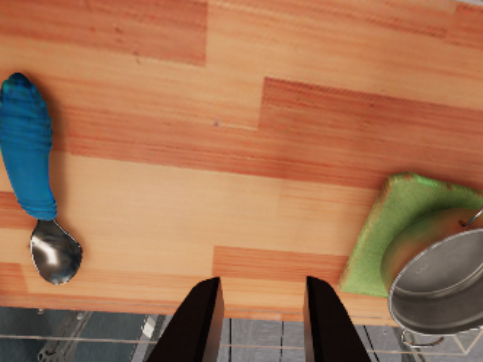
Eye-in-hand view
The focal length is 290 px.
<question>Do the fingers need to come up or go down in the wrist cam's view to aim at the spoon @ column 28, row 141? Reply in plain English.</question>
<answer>In the wrist camera image, pointing straight at the spoon requires the gripper to move up.</answer>
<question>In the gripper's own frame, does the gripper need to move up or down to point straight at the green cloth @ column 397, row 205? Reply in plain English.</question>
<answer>In the gripper's frame, the vertical direction toward the green cloth @ column 397, row 205 is down.</answer>
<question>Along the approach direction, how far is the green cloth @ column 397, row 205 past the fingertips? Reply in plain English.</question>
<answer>Counting only the direction the gripper points, the green cloth @ column 397, row 205 is ahead of the jaw tips by 71 millimeters.</answer>
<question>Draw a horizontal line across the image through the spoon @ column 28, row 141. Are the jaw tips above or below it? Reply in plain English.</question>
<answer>The jaw tips appear below the spoon @ column 28, row 141 in the image.</answer>
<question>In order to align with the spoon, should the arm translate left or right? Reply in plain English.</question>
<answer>To line up with the spoon, the gripper must shift left.</answer>
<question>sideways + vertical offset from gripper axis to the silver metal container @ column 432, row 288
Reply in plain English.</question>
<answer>To center the silver metal container @ column 432, row 288 on the tool axis, the gripper moves 130 millimeters to the right and 92 millimeters down.</answer>
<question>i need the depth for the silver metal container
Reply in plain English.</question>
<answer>The silver metal container is at a depth of 227 millimeters.</answer>
